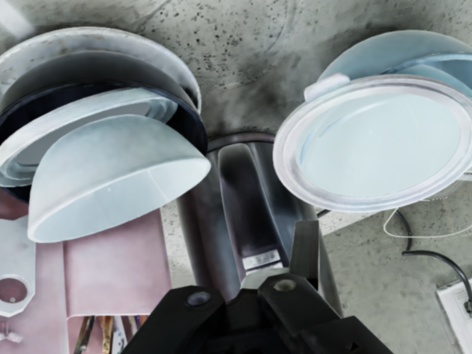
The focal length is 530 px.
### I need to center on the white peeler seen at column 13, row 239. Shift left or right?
left

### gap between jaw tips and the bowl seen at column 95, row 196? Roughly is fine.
approximately 39 centimetres

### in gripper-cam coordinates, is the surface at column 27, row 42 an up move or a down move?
up

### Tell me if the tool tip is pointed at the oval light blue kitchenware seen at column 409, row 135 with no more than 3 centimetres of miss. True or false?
false

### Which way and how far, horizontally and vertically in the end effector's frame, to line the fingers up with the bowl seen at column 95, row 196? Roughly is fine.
24 centimetres left, then 10 centimetres down

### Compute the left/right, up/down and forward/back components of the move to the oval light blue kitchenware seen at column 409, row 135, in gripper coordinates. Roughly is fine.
4 centimetres right, then 4 centimetres down, then 31 centimetres forward

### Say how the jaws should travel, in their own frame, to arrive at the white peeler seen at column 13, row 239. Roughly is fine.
29 centimetres left, then 12 centimetres down, then 23 centimetres forward

